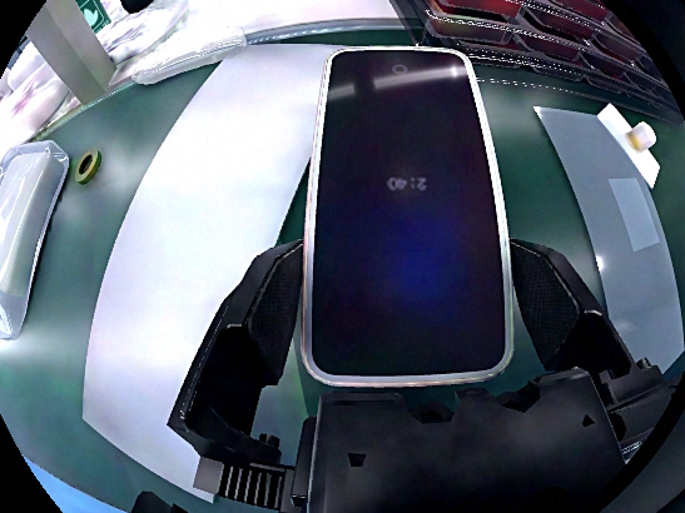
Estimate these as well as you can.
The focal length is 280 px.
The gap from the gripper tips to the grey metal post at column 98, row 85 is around 34.7 cm.
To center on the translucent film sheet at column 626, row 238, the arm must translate right.
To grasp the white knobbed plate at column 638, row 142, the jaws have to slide right.
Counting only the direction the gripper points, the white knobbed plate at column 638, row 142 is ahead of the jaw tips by 11.4 cm.
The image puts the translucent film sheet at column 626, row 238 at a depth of 15.4 cm.
